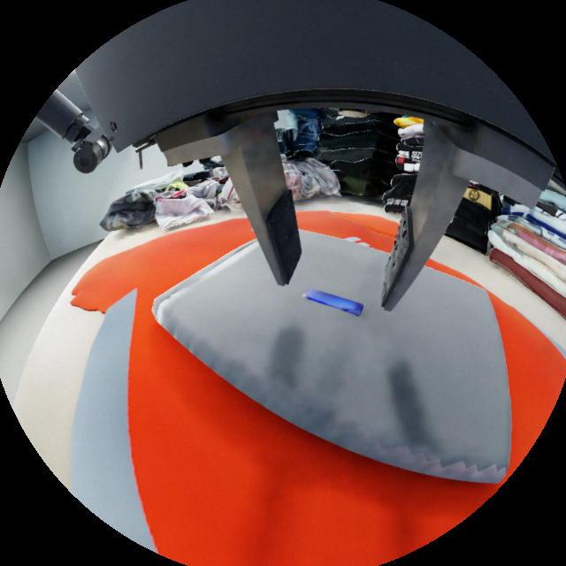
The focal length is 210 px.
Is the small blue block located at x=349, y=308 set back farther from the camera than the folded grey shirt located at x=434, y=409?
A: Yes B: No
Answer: A
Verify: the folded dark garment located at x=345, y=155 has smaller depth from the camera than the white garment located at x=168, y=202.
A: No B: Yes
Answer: A
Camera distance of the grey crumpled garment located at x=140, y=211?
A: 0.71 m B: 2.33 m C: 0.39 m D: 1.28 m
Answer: C
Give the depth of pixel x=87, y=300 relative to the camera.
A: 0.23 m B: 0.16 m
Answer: B
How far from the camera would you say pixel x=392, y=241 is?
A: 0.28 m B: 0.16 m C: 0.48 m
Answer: A
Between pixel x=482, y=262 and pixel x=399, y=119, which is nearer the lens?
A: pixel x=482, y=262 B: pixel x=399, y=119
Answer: A
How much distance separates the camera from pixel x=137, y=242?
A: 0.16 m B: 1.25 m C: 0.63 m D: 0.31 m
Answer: D
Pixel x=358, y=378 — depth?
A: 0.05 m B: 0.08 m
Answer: B
